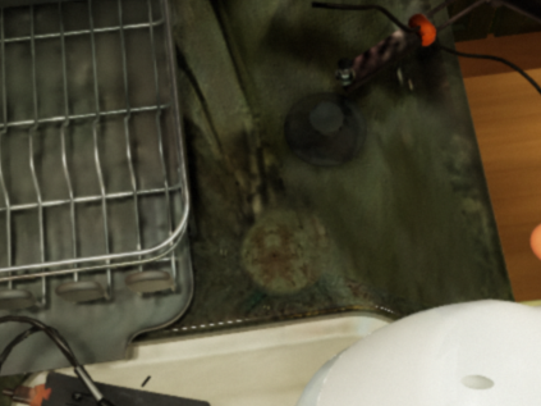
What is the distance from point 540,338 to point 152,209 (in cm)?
65.0

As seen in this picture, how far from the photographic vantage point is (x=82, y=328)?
1.01 metres

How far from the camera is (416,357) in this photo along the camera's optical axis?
17.56 inches

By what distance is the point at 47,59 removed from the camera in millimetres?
1110

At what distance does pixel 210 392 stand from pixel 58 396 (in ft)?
1.10

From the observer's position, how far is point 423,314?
479mm

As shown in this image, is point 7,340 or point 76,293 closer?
point 76,293

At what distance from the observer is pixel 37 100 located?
3.587 ft

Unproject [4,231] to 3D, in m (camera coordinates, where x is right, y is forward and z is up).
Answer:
(-0.257, 1.043, -0.027)

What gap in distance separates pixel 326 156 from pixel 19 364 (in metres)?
0.36

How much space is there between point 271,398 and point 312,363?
9.2 centimetres

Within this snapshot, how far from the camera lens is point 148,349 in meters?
1.05

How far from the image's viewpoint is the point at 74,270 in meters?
0.96

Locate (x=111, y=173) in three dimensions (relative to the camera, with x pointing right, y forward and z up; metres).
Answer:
(-0.157, 1.064, 0.029)

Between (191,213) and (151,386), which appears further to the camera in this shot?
(151,386)

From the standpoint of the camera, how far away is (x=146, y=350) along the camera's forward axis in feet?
3.44

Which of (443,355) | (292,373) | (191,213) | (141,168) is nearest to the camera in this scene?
(443,355)
